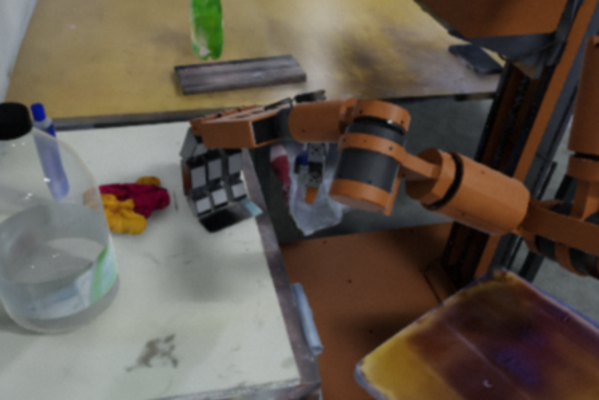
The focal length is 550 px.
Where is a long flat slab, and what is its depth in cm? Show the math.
Pixel: (250, 74)
Edge pixels: (177, 81), (301, 68)
Size in pixels = √((301 − 177)² + (81 − 68)²) = 125 px
True size ≈ 28.6 cm
Depth = focal length × true size / size in pixels = 550 × 28.6 / 125 = 125.8 cm
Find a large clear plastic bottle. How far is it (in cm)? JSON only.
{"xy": [14, 191], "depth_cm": 59.8}
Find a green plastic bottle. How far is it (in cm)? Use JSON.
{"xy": [211, 44], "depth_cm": 130.6}
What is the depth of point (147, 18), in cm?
153.4
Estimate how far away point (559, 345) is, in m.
0.721
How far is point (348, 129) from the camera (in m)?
0.595
